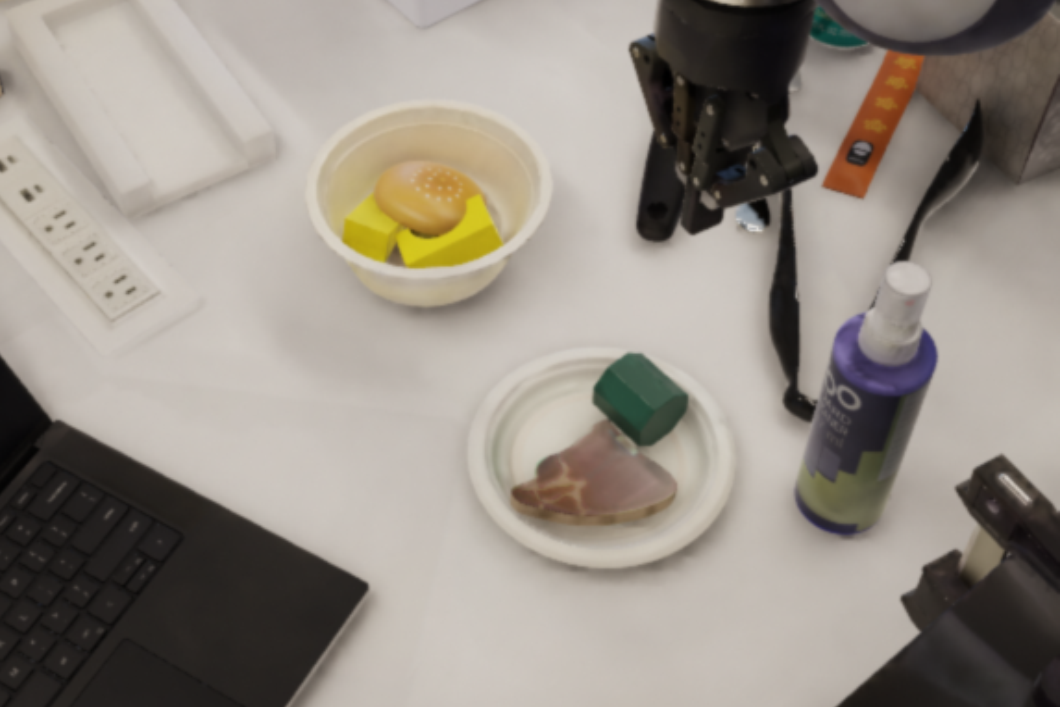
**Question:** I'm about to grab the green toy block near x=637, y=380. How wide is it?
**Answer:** 54 mm

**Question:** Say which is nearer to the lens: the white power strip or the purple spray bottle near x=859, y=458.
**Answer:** the purple spray bottle

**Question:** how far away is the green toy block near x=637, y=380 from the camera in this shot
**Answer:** 912 mm

